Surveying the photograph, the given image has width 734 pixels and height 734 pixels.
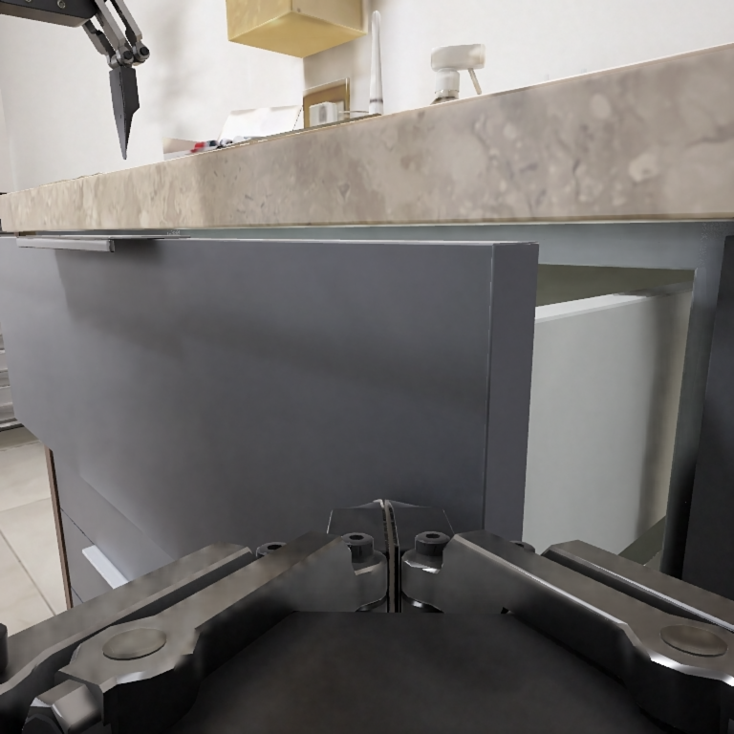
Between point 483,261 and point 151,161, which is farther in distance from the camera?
point 151,161

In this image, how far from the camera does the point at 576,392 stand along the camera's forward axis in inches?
7.92

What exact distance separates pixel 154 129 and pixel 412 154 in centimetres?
161.1

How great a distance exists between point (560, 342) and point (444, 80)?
0.611 meters

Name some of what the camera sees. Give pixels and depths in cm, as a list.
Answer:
- grey drawer [79,549]: 97.3 cm

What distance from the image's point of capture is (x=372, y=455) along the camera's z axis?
163mm

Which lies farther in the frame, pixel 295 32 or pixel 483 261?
pixel 295 32

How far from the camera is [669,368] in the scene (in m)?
0.257

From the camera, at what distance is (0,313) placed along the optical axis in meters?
0.484

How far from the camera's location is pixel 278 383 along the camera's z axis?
0.192m

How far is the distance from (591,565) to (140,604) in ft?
0.176

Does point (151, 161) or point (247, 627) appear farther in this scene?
point (151, 161)

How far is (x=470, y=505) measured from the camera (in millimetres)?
139

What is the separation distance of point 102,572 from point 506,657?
2.946 feet

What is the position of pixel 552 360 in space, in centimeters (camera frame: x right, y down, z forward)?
(5.9, -0.2, 18.7)

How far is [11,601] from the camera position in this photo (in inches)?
58.12

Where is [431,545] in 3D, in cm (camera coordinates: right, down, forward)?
(1.0, 2.8, 9.3)

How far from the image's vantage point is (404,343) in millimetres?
147
